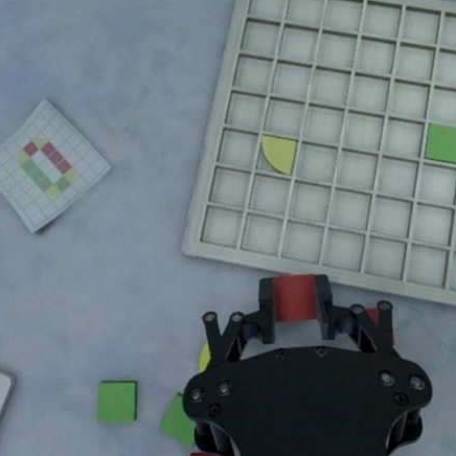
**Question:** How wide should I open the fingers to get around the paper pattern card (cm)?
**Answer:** 7.2 cm

